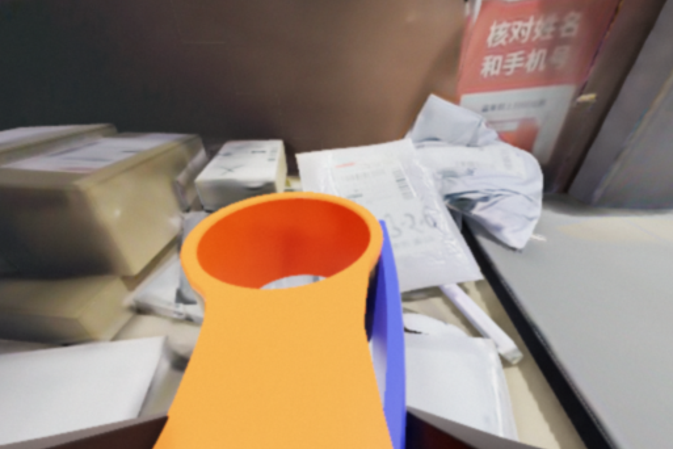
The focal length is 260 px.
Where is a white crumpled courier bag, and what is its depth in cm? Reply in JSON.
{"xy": [446, 138], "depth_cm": 34.0}
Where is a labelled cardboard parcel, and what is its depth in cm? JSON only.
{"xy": [64, 210], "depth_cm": 17.4}
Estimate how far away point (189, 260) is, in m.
0.09
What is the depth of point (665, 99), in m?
0.25
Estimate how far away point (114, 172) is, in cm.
18.9
